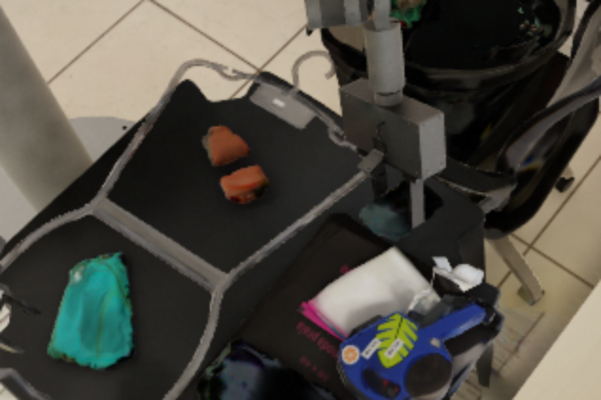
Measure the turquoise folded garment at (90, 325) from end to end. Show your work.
Real size: about 17.4 cm
Endpoints: (90, 258), (90, 367)
Size in pixels = 367 - 258 = 109 px
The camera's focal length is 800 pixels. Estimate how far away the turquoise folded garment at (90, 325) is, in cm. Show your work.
Depth = focal length * real size / size in pixels = 800 * 17.4 / 109 = 127.7 cm
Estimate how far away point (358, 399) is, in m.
1.15
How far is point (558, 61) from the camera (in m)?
1.69
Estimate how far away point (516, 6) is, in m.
1.54
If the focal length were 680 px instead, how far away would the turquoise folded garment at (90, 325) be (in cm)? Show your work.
Depth = focal length * real size / size in pixels = 680 * 17.4 / 109 = 108.6 cm
